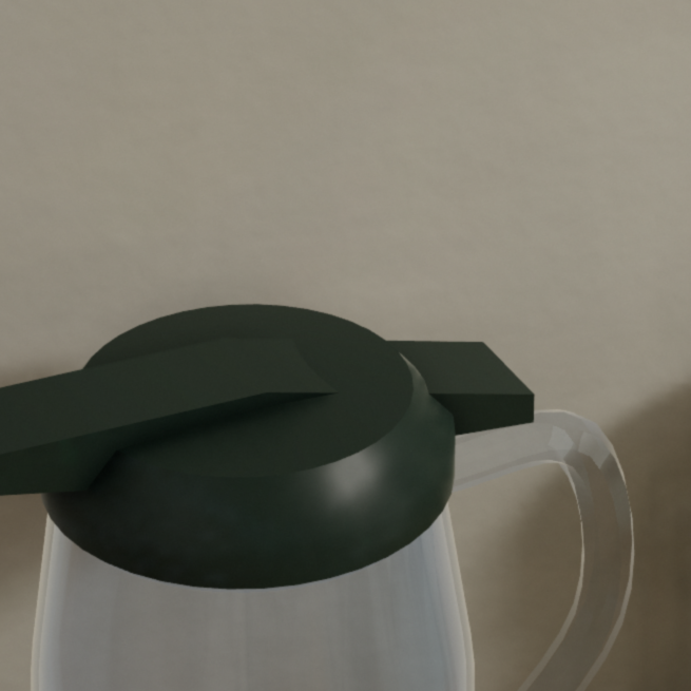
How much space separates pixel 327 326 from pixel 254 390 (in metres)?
0.043

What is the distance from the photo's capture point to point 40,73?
745 mm

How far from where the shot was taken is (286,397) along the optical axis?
27.87 inches

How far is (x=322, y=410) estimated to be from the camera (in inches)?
27.82

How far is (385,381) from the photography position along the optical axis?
72.0 centimetres

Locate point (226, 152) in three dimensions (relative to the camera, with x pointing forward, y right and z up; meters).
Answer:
(0.777, -0.030, 0.049)

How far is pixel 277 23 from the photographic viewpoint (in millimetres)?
766

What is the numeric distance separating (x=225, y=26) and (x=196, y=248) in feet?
0.201

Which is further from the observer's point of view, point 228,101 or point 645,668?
point 645,668

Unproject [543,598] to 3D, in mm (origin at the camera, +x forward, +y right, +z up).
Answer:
(893, 58, -74)

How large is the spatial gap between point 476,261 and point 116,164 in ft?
0.372

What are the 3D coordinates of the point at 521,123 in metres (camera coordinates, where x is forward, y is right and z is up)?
(0.811, 0.047, 0.059)

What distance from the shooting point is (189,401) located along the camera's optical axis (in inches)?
27.62

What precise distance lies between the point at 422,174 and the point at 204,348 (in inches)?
4.28

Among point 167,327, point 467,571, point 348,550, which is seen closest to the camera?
point 348,550

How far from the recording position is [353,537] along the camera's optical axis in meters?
0.689

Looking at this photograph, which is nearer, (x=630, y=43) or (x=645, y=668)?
(x=630, y=43)

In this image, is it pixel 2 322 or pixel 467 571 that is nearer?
pixel 2 322

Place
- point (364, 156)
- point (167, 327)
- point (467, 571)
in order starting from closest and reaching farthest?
point (167, 327) → point (364, 156) → point (467, 571)

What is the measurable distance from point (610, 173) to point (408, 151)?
6.3cm

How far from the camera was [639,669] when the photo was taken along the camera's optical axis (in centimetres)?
92.2

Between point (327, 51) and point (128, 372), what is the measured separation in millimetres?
113

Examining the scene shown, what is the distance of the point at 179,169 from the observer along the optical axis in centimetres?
77.4
